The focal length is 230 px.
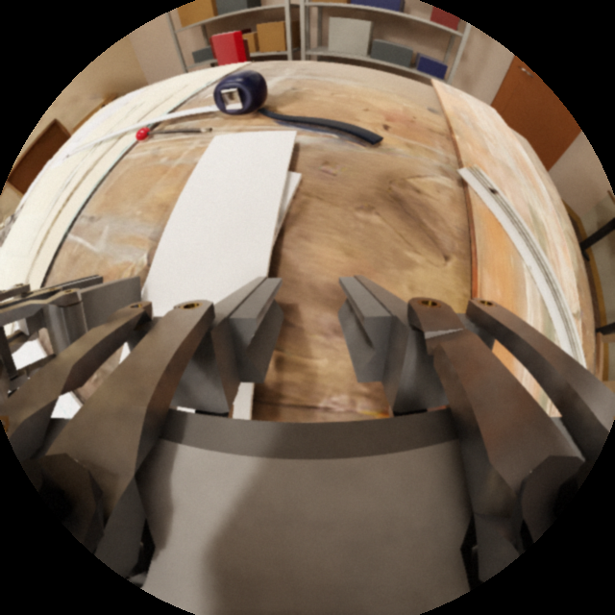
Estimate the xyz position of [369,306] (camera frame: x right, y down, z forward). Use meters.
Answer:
(0.018, 0.000, 0.065)

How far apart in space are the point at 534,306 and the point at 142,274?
0.312 metres

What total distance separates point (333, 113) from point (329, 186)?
0.470 feet

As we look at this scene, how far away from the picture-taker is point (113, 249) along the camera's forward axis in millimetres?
147

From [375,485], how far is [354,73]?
545mm

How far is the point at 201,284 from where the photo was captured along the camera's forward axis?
0.391ft

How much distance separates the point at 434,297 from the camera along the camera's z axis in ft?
0.429

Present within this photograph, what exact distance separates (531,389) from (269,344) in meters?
0.187

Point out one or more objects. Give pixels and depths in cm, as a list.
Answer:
- red-tipped dark rod (144, 132): 19.0 cm
- aluminium cutting ruler (524, 233): 13.1 cm
- dark blue tape measure (236, 98): 16.7 cm

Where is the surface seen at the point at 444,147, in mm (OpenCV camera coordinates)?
(161, -189, 184)

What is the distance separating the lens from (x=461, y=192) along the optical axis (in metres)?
0.160

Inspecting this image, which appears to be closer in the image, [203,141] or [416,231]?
[416,231]

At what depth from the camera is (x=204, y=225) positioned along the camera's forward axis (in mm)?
131

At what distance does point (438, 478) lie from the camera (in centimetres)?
1.4

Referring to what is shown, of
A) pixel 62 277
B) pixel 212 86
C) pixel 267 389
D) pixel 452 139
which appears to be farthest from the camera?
pixel 212 86

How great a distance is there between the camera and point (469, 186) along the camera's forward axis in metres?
0.150

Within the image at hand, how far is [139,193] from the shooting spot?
166 mm

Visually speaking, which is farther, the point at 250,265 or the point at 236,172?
the point at 236,172
